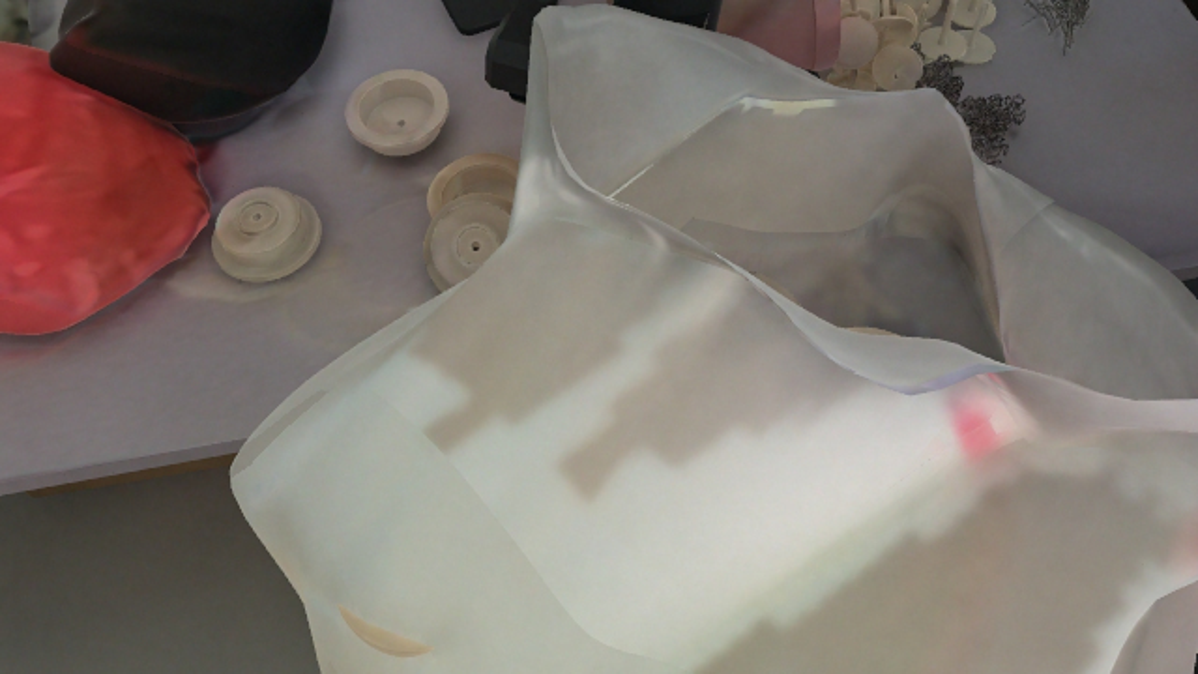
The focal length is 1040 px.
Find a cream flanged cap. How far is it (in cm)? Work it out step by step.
Position in the image: (395, 100)
Opposite edges: (344, 112), (447, 112)
Span in the image = 447 - 344 = 103 px
Real span: about 7.2 cm
Distance from the camera = focal length * real span / span in the image = 1040 * 7.2 / 103 = 72.7 cm
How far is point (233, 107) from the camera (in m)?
0.72
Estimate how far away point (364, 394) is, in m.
0.41
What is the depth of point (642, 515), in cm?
36.7
